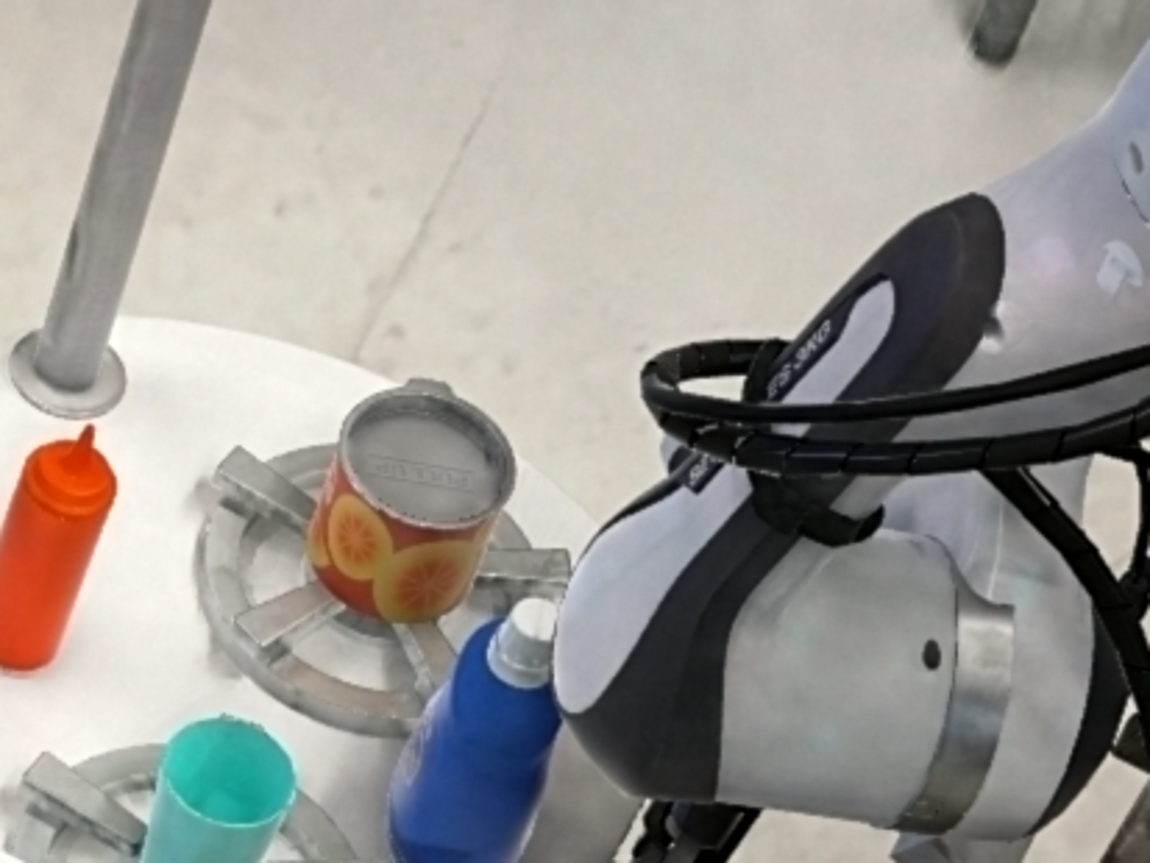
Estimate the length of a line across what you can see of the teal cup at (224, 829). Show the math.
True size ~ 4.4 cm
Endpoints: (153, 794), (267, 851)
Size in pixels = sqrt((267 - 153)**2 + (851 - 794)**2) = 127 px
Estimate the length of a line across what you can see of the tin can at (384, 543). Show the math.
True size ~ 6.3 cm
Endpoints: (312, 518), (475, 576)
Size in pixels = sqrt((475 - 312)**2 + (576 - 518)**2) = 173 px
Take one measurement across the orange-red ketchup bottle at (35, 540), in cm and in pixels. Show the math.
True size ~ 3.4 cm
Endpoints: (0, 528), (91, 561)
Size in pixels = sqrt((91 - 0)**2 + (561 - 528)**2) = 97 px
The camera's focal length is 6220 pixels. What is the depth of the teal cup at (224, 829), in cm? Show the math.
Distance = focal length * true size / size in pixels = 6220 * 4.4 / 127 = 215.5 cm
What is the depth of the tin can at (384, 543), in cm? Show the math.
Distance = focal length * true size / size in pixels = 6220 * 6.3 / 173 = 226.5 cm
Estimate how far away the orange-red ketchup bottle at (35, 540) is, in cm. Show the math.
Distance = focal length * true size / size in pixels = 6220 * 3.4 / 97 = 218.0 cm
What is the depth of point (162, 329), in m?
2.36
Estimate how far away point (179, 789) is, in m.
2.17
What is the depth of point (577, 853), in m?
2.26
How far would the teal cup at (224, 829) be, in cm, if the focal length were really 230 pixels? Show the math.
Distance = focal length * true size / size in pixels = 230 * 4.4 / 127 = 8.0 cm
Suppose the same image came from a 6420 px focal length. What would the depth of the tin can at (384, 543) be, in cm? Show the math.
Distance = focal length * true size / size in pixels = 6420 * 6.3 / 173 = 233.8 cm
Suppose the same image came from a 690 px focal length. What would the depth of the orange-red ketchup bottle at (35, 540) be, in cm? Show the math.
Distance = focal length * true size / size in pixels = 690 * 3.4 / 97 = 24.2 cm
